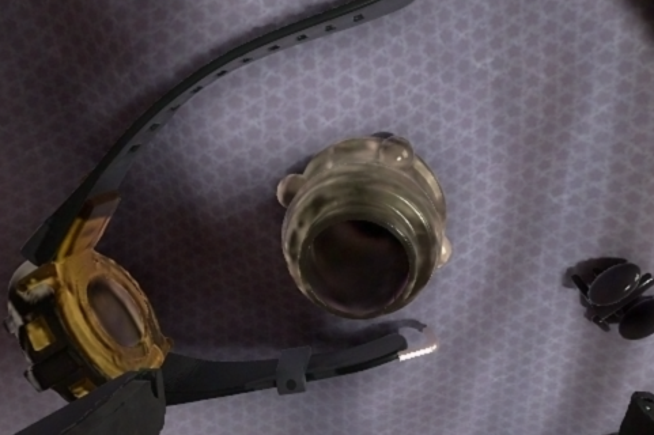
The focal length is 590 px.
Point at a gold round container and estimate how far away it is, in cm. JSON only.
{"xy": [396, 219], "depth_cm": 13.6}
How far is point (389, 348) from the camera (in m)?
0.17
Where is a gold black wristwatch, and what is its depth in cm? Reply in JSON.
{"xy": [90, 320], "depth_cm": 14.7}
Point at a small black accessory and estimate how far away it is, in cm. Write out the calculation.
Position in the image: (645, 324)
Opposite edges: (609, 267), (644, 338)
Size in pixels = sqrt((644 - 609)^2 + (338 - 267)^2) = 79 px
Real size ≈ 2.1 cm
Distance = focal length * real size / size in pixels = 590 * 2.1 / 79 = 15.7 cm
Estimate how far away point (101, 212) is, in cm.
15.3
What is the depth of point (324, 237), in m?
0.16
